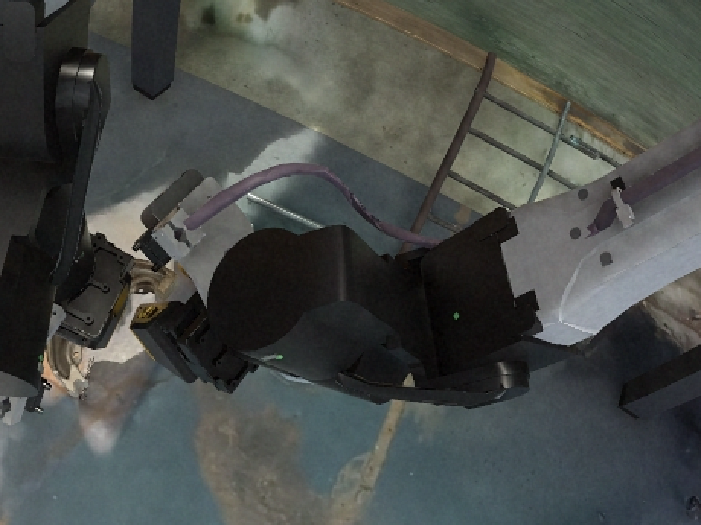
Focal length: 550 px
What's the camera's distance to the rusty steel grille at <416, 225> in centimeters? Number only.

65.6

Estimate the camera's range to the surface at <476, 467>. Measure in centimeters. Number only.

58.2

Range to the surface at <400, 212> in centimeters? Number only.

72.3

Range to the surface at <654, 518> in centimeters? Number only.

61.2

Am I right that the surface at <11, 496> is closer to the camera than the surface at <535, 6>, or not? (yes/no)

yes

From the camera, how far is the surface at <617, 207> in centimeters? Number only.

19.9

